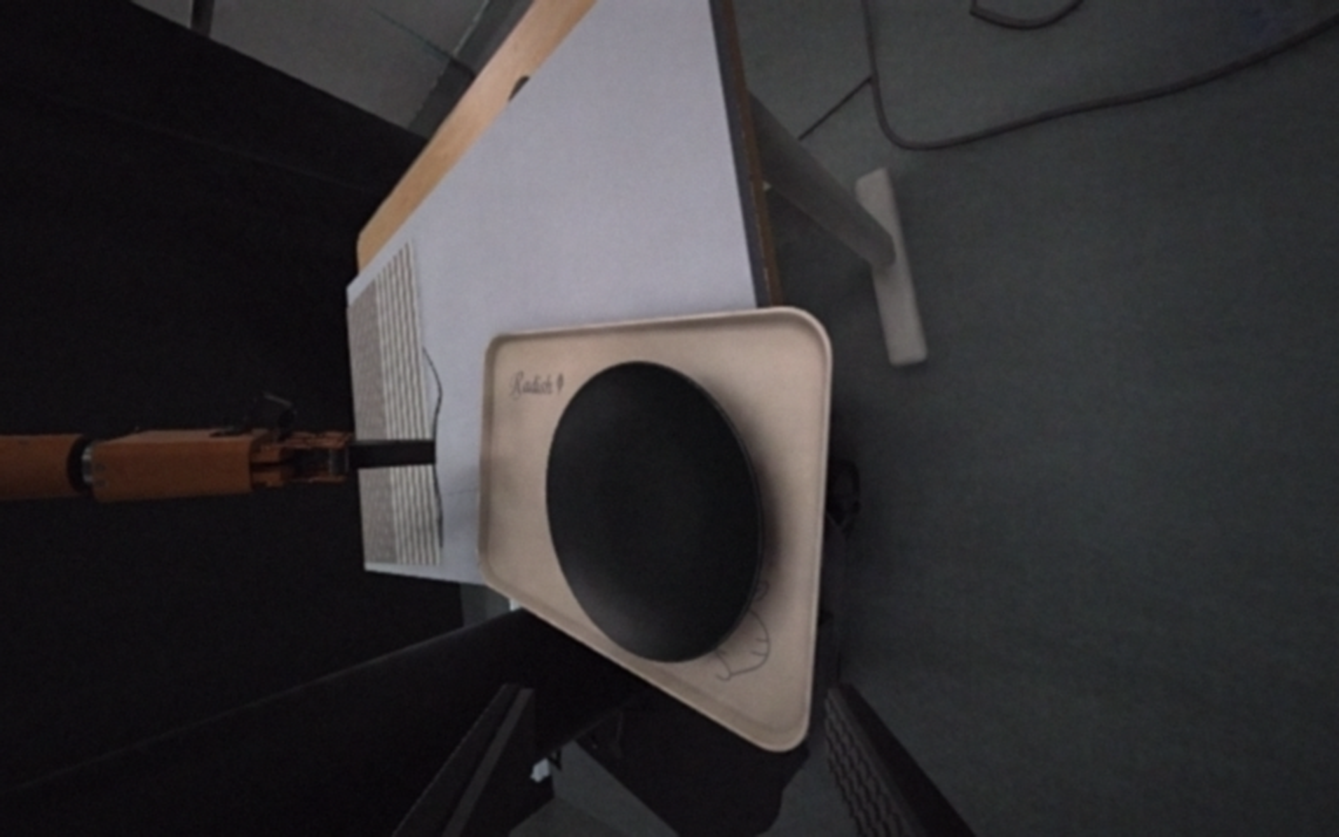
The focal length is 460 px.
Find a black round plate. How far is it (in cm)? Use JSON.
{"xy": [626, 537], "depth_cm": 35.4}
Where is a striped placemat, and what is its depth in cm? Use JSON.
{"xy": [379, 389], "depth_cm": 72.7}
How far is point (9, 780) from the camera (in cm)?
87.4
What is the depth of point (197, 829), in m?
0.29
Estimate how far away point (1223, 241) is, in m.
0.57
